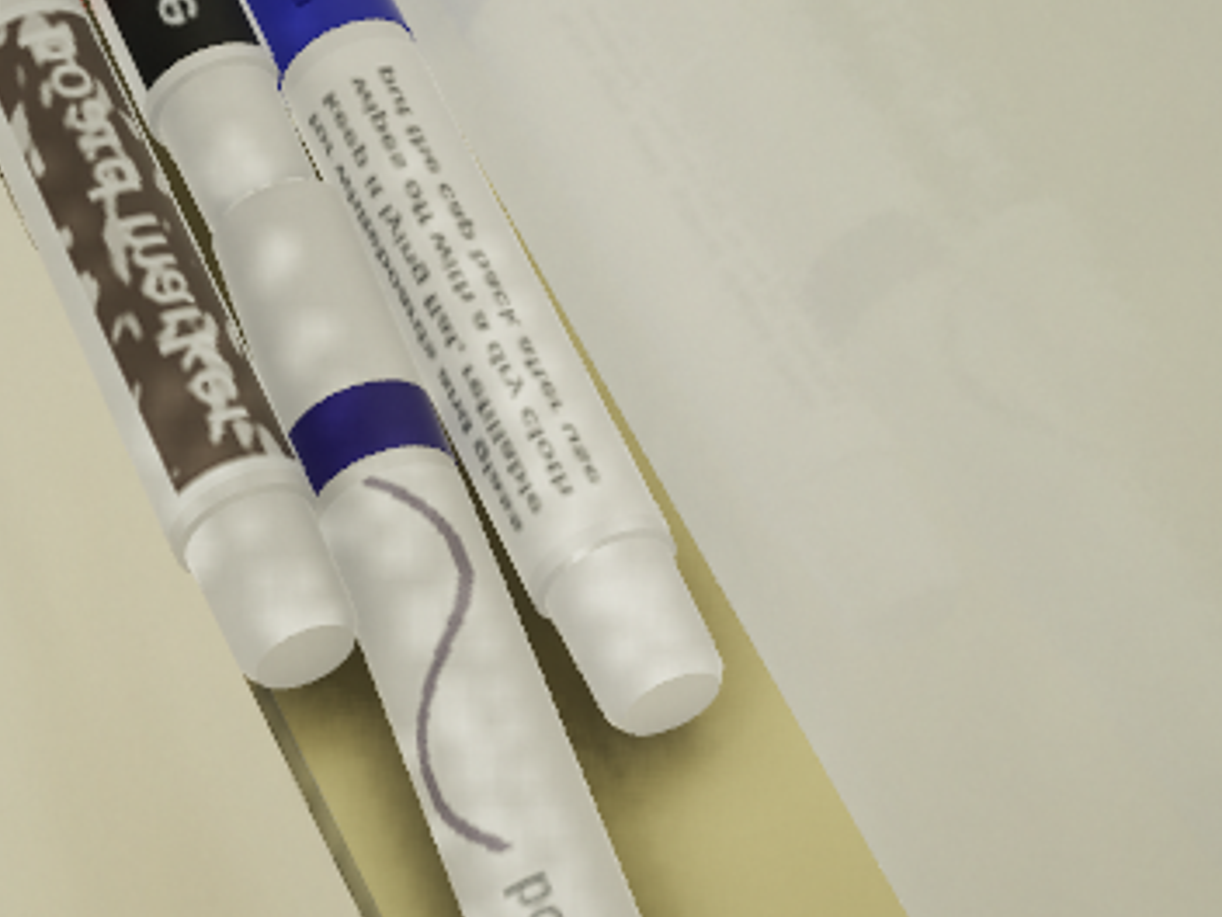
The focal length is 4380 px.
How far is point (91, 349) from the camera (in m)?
0.514
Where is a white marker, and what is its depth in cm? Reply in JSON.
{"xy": [505, 856], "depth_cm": 47.0}
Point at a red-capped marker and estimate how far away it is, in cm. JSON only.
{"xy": [130, 262], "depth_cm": 51.4}
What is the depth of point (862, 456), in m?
0.460
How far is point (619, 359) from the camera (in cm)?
52.1
